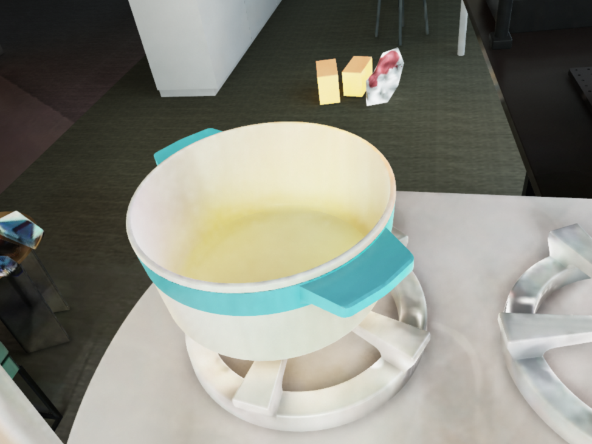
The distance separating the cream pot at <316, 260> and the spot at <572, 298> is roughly 13.9 centimeters.
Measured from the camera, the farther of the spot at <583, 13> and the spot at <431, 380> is the spot at <583, 13>.
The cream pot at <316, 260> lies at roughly 28.2 centimeters from the camera.
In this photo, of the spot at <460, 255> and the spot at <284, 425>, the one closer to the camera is the spot at <284, 425>.
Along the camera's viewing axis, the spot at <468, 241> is 31.9 centimeters out.
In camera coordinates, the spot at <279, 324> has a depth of 21.0 centimeters.
